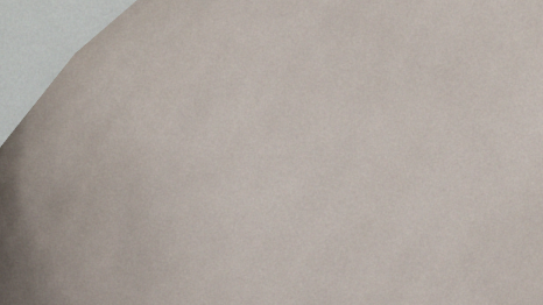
### distance camera the surface at (69, 156)
I need it in centimeters.
approx. 6.5cm

### The surface at (180, 63) is how far from the camera (centimeters)?
approx. 6.5cm

### What is the distance between the surface at (69, 156) and the surface at (307, 222), measured point to point (centimeters)?
approx. 1.3cm

### Distance of the surface at (161, 123) from the lens (centimeters)?
approx. 6.3cm

### camera to the surface at (58, 169) distance pls
I need it in centimeters.
approx. 6.5cm

